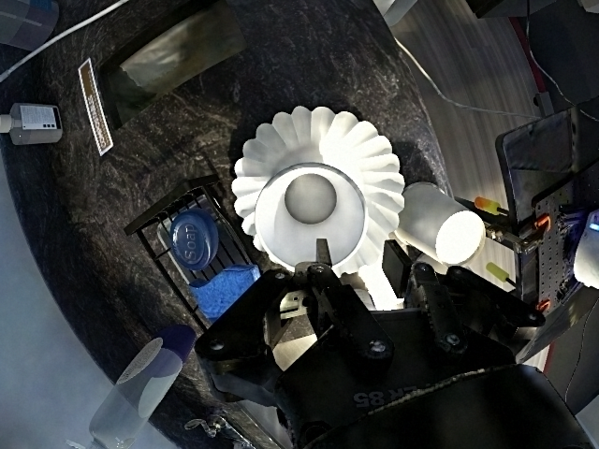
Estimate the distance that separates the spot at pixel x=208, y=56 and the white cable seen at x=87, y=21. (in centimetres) 32.1
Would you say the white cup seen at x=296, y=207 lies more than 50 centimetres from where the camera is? No
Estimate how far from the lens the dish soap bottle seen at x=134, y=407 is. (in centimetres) 22.0
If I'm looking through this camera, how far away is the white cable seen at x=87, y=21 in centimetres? 21.5
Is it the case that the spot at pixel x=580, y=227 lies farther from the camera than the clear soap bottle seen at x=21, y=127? Yes
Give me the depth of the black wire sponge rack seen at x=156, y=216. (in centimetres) 30.8
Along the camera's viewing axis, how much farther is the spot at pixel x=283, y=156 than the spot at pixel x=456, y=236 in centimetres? 8.6
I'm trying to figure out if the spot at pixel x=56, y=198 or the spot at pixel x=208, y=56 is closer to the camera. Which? spot at pixel x=56, y=198
